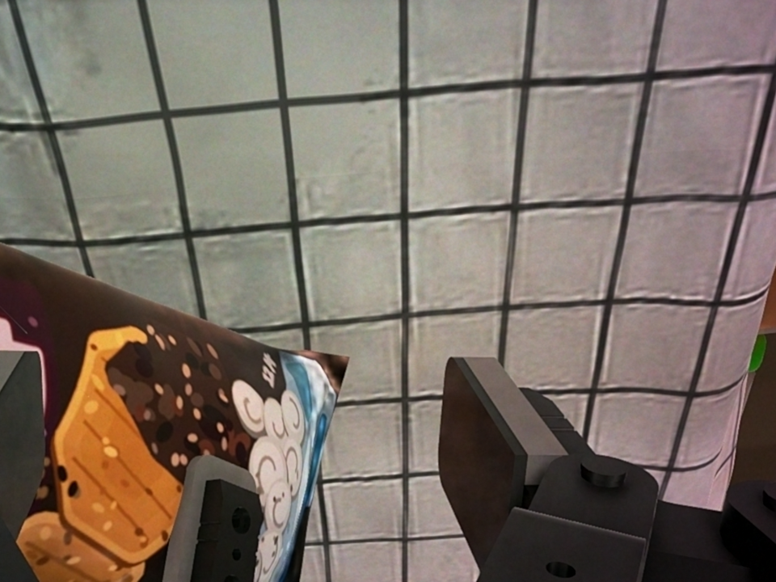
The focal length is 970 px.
Operator: With respect to the gripper, is point (426, 536) located on the left or on the right?
Robot: Right
Operator: Along the gripper frame's vertical axis, how far is point (426, 536) from where the gripper points? Roughly is fine. Say it as you would aloud.
Robot: Down: eighteen centimetres
Operator: How far are the gripper fingertips from point (363, 8)? Roughly is fine. Say it as you would aloud.
Robot: Seventeen centimetres
Operator: Looking at the gripper, is point (732, 271) off to its left or its right?
Robot: Right
Operator: how far forward along the tool axis is point (732, 271) relative to the finger tips
Roughly is fine. Say it as you would aloud.
Robot: Nineteen centimetres
Operator: Ignoring left-right and up-down, how far ahead of the fingers along the tool axis is point (426, 536)? Roughly is fine. Say it as you would aloud.
Robot: Twenty-six centimetres
